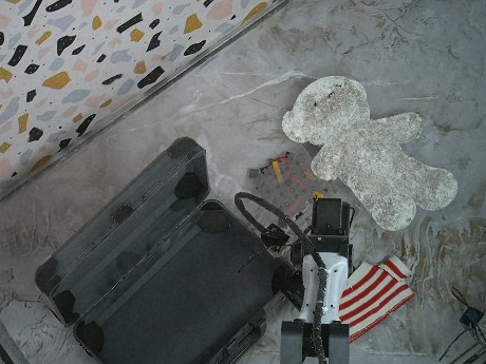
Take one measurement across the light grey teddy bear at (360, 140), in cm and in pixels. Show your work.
True span ≈ 32.0 cm
Endpoints: (300, 92), (444, 206)
Span in the image = √((444 - 300)² + (206 - 92)²) = 184 px
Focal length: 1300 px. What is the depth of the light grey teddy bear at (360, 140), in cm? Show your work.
Depth = focal length · true span / span in the image = 1300 · 32.0 / 184 = 226.1 cm
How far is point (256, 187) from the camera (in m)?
2.288
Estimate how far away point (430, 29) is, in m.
2.393
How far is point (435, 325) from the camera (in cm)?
216.1
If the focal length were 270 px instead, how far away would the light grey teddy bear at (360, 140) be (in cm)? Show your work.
Depth = focal length · true span / span in the image = 270 · 32.0 / 184 = 47.0 cm
